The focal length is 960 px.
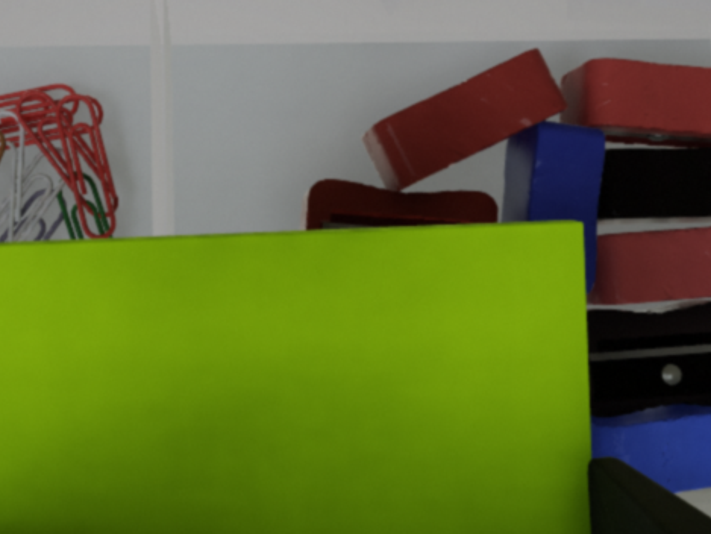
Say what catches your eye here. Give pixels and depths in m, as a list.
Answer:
- red sharpener (535, 90): 0.175 m
- black sharpener (693, 351): 0.186 m

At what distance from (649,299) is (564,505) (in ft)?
0.235

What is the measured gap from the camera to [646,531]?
0.323ft

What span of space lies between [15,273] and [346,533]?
0.046m

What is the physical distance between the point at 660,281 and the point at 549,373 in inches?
2.88

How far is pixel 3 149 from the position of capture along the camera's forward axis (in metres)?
0.172

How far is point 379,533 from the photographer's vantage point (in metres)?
0.112

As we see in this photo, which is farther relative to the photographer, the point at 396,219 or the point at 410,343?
the point at 396,219

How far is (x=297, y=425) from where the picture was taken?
0.358ft

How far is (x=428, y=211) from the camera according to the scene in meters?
0.178

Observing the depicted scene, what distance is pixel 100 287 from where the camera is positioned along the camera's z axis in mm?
104

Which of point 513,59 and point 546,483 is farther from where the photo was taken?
point 513,59

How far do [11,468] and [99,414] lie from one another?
11mm

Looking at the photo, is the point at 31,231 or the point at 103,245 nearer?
the point at 103,245

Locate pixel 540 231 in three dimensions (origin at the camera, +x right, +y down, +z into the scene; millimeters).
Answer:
(20, -4, 111)

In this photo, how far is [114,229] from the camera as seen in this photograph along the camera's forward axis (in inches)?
7.03

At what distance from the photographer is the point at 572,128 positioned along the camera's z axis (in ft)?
0.579

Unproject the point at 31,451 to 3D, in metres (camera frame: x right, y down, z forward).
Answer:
(-0.035, 0.020, 0.105)
